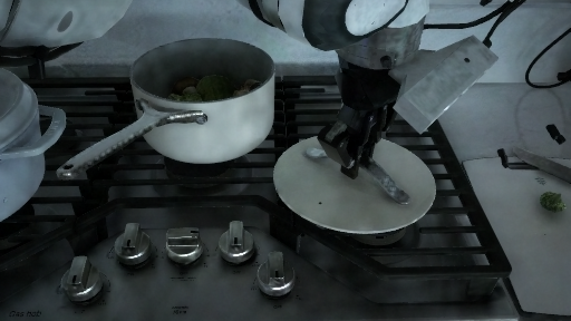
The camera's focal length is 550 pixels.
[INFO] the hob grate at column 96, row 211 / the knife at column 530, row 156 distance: 64.5 cm
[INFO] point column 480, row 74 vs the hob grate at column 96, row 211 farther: the hob grate at column 96, row 211
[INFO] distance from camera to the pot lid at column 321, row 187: 67.2 cm
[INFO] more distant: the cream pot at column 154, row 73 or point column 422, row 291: the cream pot at column 154, row 73
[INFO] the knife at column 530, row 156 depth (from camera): 86.3 cm
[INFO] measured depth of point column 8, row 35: 25.1 cm
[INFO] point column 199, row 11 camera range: 97.0 cm
